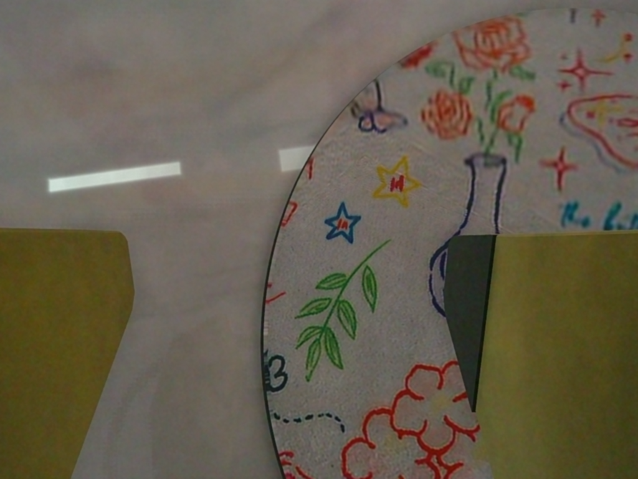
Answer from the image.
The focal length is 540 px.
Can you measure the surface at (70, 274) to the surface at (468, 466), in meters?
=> Just about 0.099 meters.
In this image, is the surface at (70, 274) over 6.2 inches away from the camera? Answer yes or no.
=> No
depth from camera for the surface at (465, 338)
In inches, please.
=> Roughly 3.3 inches from the viewpoint.
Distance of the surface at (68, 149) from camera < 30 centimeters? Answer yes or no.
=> Yes
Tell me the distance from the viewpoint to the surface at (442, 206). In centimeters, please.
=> Around 14.4 centimeters.
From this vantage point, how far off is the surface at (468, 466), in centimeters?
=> Around 12.7 centimeters.
